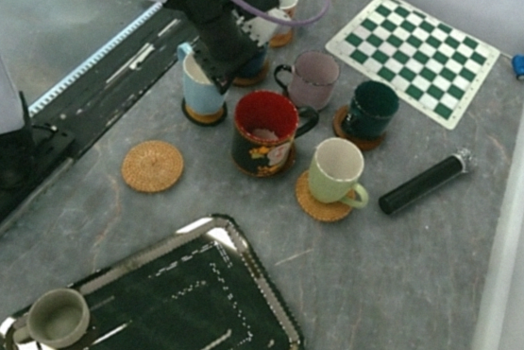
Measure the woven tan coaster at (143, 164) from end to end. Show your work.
Physical size ≈ 9.8 cm
Opposite edges: (127, 154), (178, 179)
Apparent size = √((178 − 127)² + (179 − 154)²) = 57 px
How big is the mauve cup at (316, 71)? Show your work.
Physical size ≈ 11.3 cm
Opposite edges: (289, 96), (333, 57)
Apparent size = √((333 − 289)² + (96 − 57)²) = 59 px
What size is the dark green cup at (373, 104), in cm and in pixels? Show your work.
Physical size ≈ 11.6 cm
Opposite edges: (360, 138), (383, 82)
Apparent size = √((383 − 360)² + (138 − 82)²) = 61 px
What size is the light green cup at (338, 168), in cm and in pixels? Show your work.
Physical size ≈ 10.6 cm
Opposite edges: (338, 138), (338, 200)
Apparent size = 200 − 138 = 62 px
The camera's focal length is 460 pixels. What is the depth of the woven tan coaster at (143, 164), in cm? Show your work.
Distance = focal length × physical size / apparent size = 460 × 9.8 / 57 = 79.1 cm
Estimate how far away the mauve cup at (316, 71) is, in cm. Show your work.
Distance = focal length × physical size / apparent size = 460 × 11.3 / 59 = 88.1 cm
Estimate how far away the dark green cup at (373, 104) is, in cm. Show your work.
Distance = focal length × physical size / apparent size = 460 × 11.6 / 61 = 87.5 cm
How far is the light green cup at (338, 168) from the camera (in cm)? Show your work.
Distance = focal length × physical size / apparent size = 460 × 10.6 / 62 = 78.6 cm
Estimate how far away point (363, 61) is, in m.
1.052
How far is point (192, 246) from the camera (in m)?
0.726
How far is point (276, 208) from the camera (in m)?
0.797
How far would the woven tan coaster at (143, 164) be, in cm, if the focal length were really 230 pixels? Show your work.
Distance = focal length × physical size / apparent size = 230 × 9.8 / 57 = 39.5 cm
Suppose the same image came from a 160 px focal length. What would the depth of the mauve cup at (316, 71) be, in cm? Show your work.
Distance = focal length × physical size / apparent size = 160 × 11.3 / 59 = 30.6 cm
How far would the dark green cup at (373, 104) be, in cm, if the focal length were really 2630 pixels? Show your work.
Distance = focal length × physical size / apparent size = 2630 × 11.6 / 61 = 500.1 cm
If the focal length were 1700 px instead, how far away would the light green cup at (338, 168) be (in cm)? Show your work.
Distance = focal length × physical size / apparent size = 1700 × 10.6 / 62 = 290.6 cm
